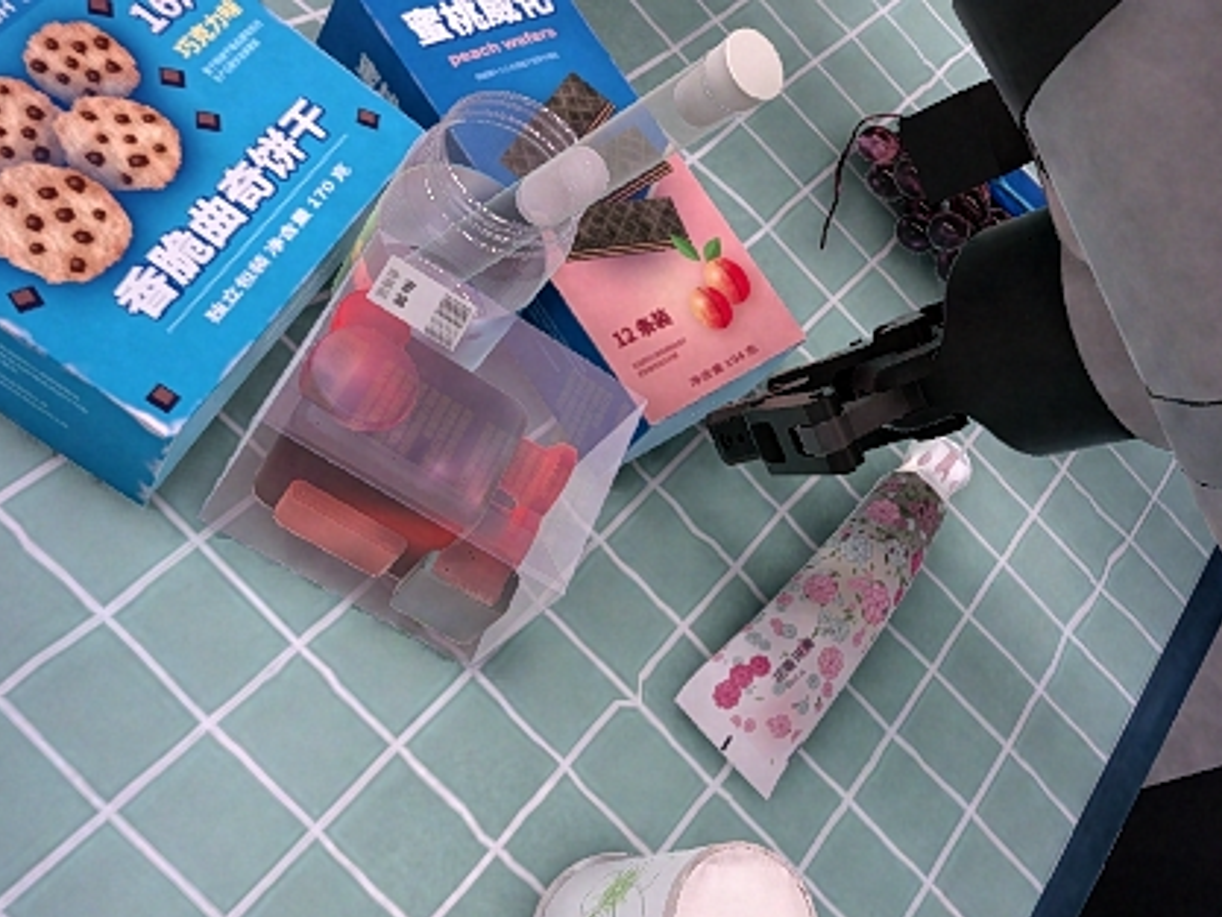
For my lab report, what is the width of the clear box @ column 373, row 499 in centimetres? Just about 10.6 centimeters.
depth from camera for the clear box @ column 373, row 499
Use centimetres. Depth: 40.9 centimeters.
